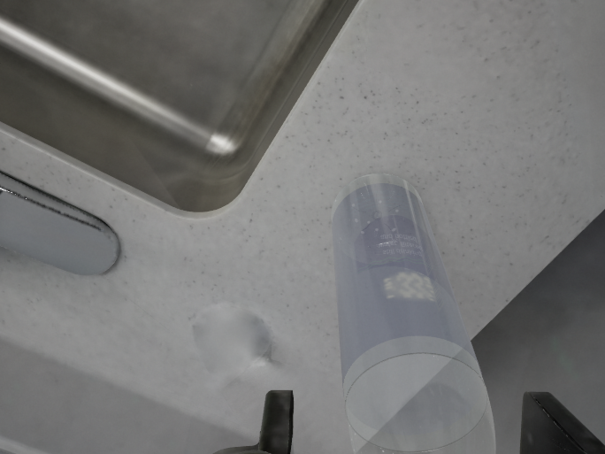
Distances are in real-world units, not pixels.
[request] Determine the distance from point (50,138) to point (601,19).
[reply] Just about 42.4 cm.
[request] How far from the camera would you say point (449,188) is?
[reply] That's 46.2 cm.
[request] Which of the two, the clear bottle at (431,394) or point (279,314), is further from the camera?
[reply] Point (279,314) is further away.
